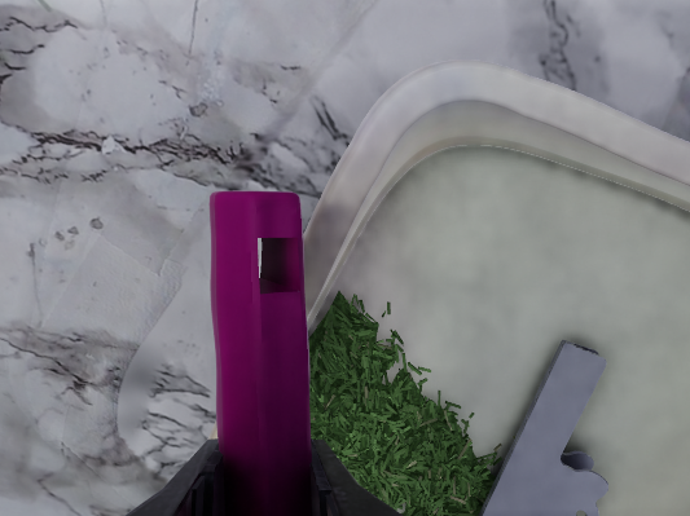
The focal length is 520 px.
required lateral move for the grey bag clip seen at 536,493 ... Right
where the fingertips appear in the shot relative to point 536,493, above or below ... Above
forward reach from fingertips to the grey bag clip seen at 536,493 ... 48 mm
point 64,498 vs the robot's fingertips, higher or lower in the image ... Lower
